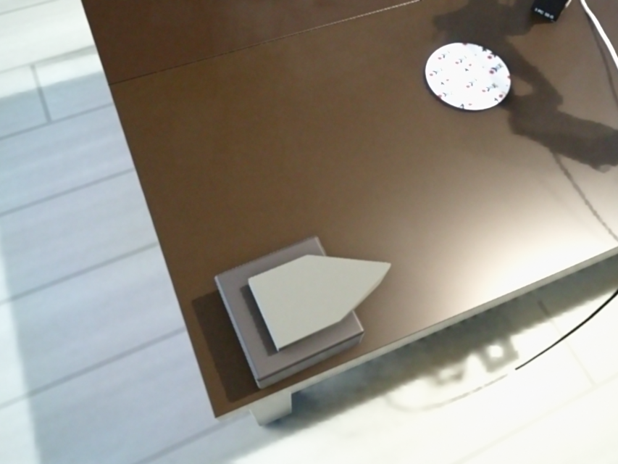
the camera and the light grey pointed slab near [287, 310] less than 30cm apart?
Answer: No.
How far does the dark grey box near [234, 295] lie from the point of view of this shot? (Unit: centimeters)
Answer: It's roughly 45.1cm from the lens.
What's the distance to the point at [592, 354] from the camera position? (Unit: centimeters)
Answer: I'd estimate 88.0cm.
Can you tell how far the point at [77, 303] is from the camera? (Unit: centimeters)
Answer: 89.9cm, roughly.
